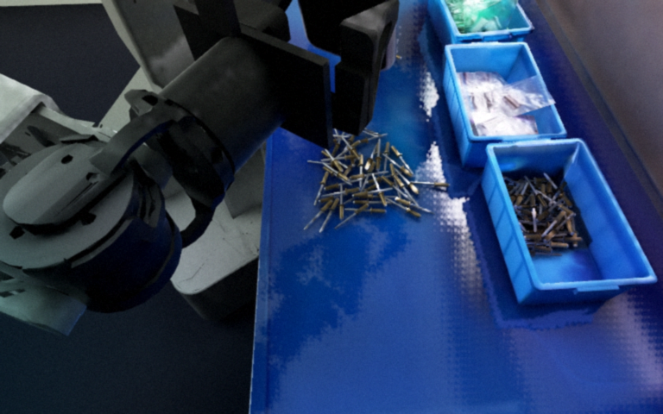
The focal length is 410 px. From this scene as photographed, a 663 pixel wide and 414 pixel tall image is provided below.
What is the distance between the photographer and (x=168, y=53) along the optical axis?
0.60m

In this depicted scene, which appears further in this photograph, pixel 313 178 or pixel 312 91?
pixel 313 178

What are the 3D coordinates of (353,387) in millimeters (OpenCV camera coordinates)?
(17, 144, 327)

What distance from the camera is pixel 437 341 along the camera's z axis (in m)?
0.34

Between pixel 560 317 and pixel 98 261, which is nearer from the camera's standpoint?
pixel 98 261

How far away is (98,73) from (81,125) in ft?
5.88

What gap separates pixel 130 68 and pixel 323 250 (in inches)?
65.75

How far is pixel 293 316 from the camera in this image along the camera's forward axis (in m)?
0.36

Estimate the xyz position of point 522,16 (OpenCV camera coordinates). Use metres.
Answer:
(0.234, -0.233, 0.504)

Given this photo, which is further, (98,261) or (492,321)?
(492,321)

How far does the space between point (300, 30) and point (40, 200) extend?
0.50 m

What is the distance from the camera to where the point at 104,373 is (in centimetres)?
104.8

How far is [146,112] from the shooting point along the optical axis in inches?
7.11

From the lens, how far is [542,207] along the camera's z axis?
0.40 m

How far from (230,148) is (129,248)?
0.224 ft

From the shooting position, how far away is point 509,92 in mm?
446

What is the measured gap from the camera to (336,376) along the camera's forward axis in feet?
1.09
